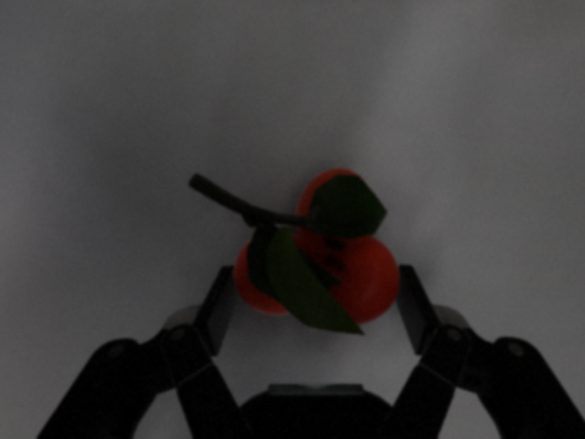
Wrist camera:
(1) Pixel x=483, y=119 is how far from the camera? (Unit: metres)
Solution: Approximately 0.135 m.
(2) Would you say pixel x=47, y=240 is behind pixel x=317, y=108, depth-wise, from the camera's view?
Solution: yes
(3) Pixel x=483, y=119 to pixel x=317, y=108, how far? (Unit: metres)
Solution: The distance is about 0.095 m.
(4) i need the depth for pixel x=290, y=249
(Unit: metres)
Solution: The depth is 0.093 m.
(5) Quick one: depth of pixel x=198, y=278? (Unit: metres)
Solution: 0.164 m, roughly.
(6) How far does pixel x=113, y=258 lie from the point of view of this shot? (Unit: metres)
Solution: Around 0.169 m.
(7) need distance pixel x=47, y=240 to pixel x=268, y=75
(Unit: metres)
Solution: approx 0.166 m
